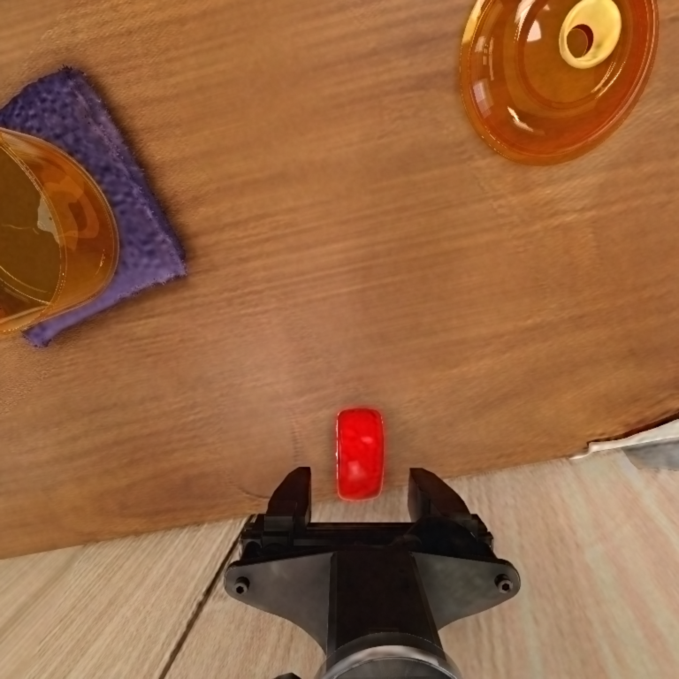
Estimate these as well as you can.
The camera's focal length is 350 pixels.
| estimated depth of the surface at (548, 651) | 140 millimeters |
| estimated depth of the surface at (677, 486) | 195 millimeters |
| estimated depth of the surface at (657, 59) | 164 millimeters |
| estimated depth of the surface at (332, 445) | 229 millimeters |
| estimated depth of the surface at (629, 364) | 212 millimeters |
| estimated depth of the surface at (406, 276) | 195 millimeters |
